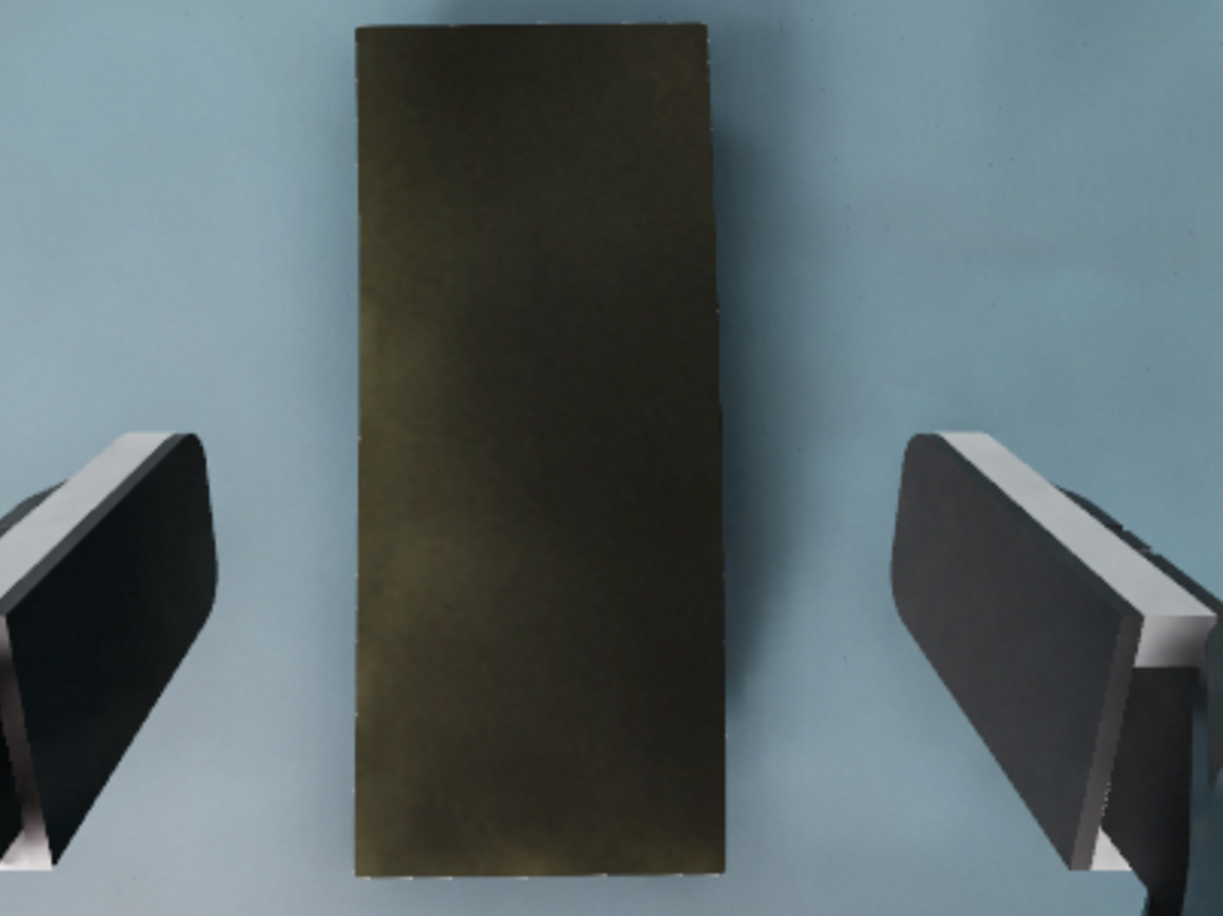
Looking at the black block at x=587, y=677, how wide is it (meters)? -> ~0.047 meters
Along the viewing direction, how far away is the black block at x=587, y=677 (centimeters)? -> ~11.6 centimeters
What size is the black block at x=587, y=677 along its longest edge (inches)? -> ~4.3 inches
